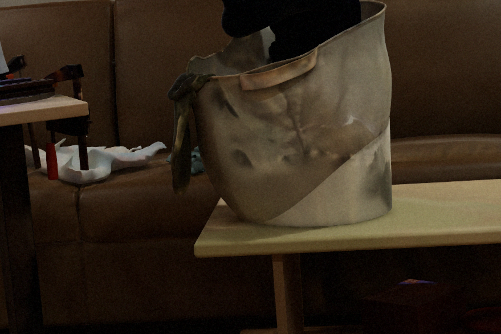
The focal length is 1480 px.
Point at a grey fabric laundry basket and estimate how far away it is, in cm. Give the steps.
Position in the image: (337, 149)
Opposite edges: (195, 122), (390, 109)
Span in the image = √((390 − 195)² + (122 − 109)²) = 195 px
Physical span ≈ 38.8 cm
Distance from the camera = focal length × physical span ÷ span in the image = 1480 × 38.8 ÷ 195 = 294.5 cm
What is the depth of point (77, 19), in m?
4.103
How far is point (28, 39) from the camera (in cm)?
410.5
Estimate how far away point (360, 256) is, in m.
3.484
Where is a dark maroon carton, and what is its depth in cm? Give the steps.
Position in the image: (390, 312)
Opposite edges: (360, 305), (459, 317)
Span in the image = √((459 − 360)² + (317 − 305)²) = 100 px
Physical span ≈ 22.4 cm
Distance from the camera = focal length × physical span ÷ span in the image = 1480 × 22.4 ÷ 100 = 331.5 cm
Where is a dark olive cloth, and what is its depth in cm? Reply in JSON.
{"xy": [192, 84], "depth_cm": 279.4}
